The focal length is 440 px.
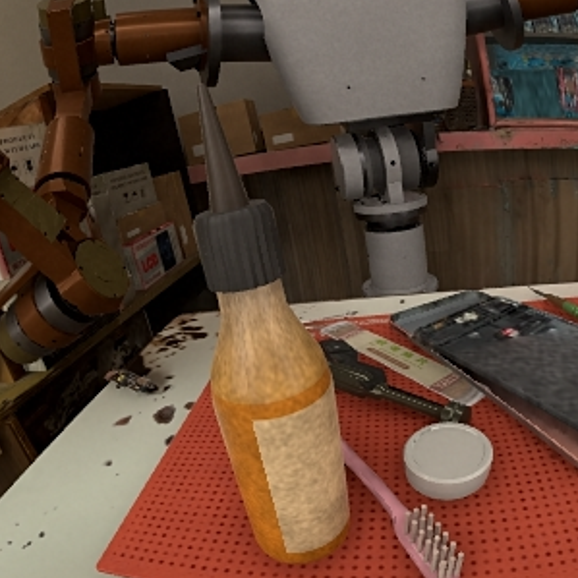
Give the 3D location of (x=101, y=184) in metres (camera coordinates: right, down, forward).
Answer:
(-0.317, -0.185, 0.704)

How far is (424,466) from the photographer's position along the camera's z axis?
13.7cm

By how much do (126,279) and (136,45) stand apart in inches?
14.43

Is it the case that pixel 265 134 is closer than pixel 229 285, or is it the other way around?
pixel 229 285

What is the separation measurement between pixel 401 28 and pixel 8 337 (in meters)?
0.60

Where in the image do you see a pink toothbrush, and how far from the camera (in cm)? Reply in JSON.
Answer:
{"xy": [445, 575], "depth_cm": 10.1}

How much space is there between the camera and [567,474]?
0.13 m

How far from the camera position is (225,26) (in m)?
0.53

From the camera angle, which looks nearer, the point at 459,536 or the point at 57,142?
the point at 459,536

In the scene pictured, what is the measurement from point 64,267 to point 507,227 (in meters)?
1.13

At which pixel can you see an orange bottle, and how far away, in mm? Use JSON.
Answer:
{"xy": [275, 408], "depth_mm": 98}

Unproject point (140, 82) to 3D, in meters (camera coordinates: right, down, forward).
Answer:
(-0.421, -0.621, 1.169)

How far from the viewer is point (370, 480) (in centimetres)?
14.4

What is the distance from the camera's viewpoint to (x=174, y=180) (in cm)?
91.1

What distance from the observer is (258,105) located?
45.09 inches

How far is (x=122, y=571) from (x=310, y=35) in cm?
59.6

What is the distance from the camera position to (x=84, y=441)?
0.673 feet

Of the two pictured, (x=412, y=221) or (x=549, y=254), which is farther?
(x=549, y=254)

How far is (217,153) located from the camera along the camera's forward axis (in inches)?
3.60
